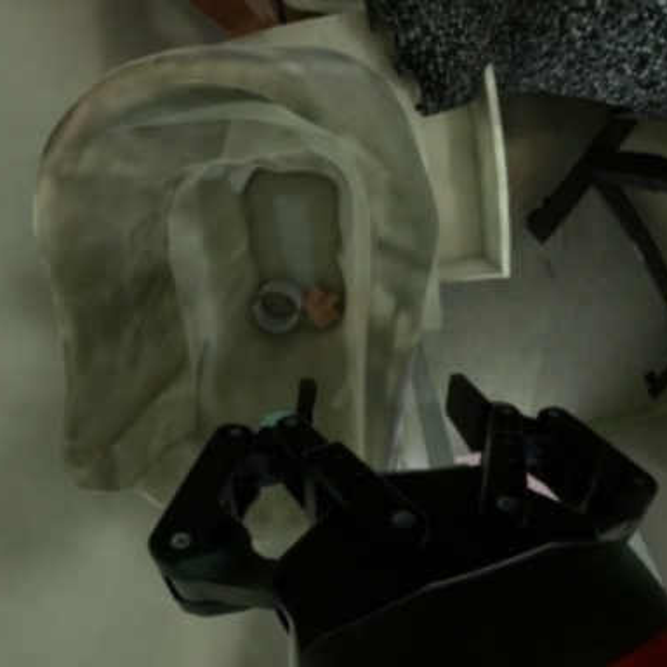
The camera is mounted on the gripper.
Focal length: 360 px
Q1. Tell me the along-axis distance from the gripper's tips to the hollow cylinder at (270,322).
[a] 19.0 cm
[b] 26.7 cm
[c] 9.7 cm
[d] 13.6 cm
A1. b

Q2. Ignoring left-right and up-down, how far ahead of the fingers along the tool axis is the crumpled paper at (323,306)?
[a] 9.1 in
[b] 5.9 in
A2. a

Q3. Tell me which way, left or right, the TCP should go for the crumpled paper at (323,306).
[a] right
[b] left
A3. b

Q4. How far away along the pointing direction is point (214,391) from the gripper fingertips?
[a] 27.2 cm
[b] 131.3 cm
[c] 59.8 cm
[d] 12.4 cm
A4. d

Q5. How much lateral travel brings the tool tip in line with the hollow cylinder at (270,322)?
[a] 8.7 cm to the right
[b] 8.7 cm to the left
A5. b

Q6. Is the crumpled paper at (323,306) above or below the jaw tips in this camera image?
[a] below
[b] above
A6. b

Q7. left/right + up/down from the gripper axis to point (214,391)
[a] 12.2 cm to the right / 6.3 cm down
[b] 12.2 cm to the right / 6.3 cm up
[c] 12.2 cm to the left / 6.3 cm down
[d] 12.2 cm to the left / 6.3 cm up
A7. c

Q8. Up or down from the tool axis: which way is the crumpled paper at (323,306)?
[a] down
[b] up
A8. a

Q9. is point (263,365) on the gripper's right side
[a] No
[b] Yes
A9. a

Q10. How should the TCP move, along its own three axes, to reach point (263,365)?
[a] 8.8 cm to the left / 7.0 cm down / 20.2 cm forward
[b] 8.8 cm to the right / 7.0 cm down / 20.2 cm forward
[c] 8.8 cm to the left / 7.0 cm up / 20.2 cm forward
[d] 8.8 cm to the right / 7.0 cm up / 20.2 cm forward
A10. a

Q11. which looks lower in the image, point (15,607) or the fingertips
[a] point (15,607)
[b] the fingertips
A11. a

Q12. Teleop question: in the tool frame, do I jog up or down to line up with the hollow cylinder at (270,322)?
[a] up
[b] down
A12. b

